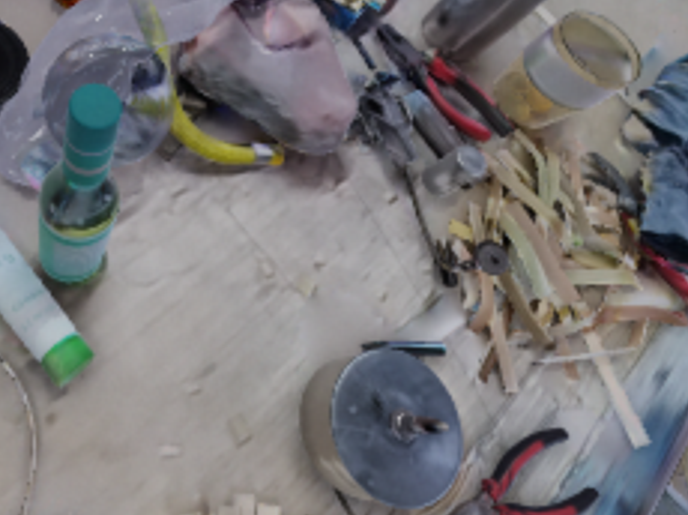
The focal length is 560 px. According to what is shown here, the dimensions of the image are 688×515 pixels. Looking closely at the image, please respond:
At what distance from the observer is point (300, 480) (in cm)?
46.6

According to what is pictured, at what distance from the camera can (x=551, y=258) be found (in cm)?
62.9

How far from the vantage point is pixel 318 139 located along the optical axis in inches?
19.24

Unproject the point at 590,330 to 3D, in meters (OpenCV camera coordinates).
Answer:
(0.207, 0.054, 0.635)

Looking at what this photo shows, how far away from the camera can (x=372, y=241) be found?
554 mm

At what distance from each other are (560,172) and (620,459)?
266 mm

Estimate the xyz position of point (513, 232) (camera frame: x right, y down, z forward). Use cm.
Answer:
(14.5, -3.4, 61.2)

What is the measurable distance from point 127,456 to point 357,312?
0.730 feet

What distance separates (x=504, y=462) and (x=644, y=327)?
20.8 centimetres

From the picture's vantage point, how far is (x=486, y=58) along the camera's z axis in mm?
699

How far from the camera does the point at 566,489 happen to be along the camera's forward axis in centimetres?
57.5

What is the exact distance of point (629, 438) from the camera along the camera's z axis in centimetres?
62.1

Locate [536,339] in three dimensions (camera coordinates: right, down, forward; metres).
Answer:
(0.149, 0.060, 0.583)

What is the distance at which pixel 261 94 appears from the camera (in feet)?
1.53

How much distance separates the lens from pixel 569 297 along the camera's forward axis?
625mm
